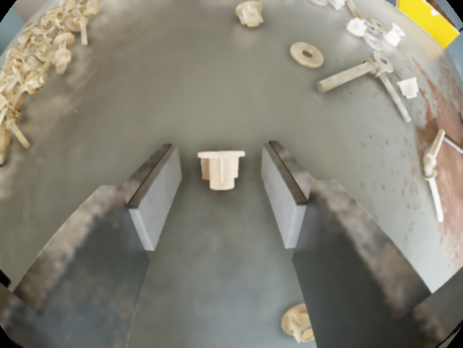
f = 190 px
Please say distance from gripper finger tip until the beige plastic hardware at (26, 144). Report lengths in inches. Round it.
8 inches from the fingertips.
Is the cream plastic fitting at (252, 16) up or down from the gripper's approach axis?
Move the gripper up.
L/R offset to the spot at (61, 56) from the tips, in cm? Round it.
From here, 16 centimeters left.
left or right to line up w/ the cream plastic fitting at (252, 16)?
The answer is right.
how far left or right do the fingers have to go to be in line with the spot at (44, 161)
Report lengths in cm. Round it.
Around 15 centimeters left.
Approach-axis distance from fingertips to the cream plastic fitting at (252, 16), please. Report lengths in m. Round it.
Close to 0.08 meters.
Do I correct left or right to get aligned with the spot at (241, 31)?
I'd say right.
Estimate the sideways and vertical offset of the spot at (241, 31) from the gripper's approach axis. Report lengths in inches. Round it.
It's 1 inch right and 3 inches up in the gripper's frame.
